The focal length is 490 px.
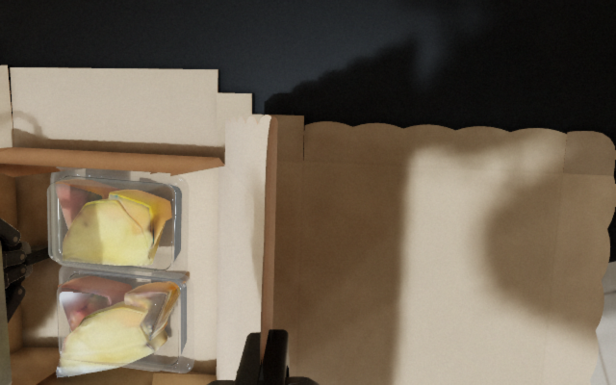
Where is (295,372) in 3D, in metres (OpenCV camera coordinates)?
(-0.012, 0.168, 0.464)

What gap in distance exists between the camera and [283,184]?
44.3 cm

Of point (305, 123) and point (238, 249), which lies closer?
point (238, 249)

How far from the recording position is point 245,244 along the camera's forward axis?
0.246 meters

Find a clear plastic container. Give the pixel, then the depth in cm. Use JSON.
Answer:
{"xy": [99, 338], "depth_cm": 43.6}

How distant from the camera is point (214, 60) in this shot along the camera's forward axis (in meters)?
0.445

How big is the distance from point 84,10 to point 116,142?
5.02 inches

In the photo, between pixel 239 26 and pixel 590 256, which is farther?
pixel 239 26

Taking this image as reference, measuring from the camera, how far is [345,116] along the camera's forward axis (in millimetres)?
427

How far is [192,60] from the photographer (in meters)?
0.449

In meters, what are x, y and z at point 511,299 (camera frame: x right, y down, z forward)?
(0.171, 0.090, 0.415)

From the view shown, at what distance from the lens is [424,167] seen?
416 mm

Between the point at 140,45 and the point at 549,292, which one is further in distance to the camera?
the point at 140,45

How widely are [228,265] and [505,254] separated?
0.230 metres

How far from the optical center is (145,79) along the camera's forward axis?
1.500 feet

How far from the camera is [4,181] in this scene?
0.484 metres

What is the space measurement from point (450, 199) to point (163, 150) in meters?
0.264

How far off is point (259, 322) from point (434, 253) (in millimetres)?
256
